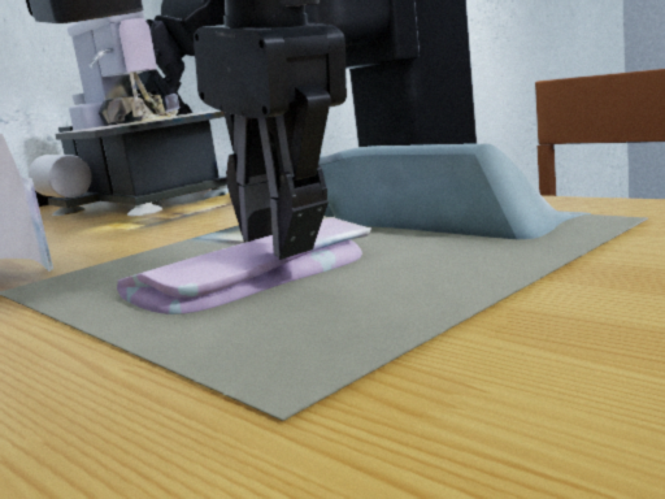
Input: Quick one: depth of the point at (24, 309) in m?
Output: about 0.468 meters
Input: Who's closer to the camera, the grey sewing mat located at (459, 278) or the overlocker machine located at (101, 147)?
Output: the grey sewing mat
Input: Is it the case that the point at (655, 489) lies farther from the camera than the wooden chair located at (631, 103)? Answer yes or no.
Output: no
Input: Judging from the image, how far is the wooden chair located at (631, 103) from the grey sewing mat located at (459, 278) in m?
Output: about 1.365 meters
Input: Work out which of the point at (455, 83) and the point at (418, 187) is closer to the camera.
Output: the point at (418, 187)
Input: depth from camera for the point at (401, 463)
Use m.
Output: about 0.226 meters
Input: Depth-wise, the point at (42, 235) or the point at (629, 430): which comes first?
Output: the point at (629, 430)
Input: Q: distance between the overlocker machine located at (101, 147) and the point at (24, 309) in m?
Output: about 0.414 meters
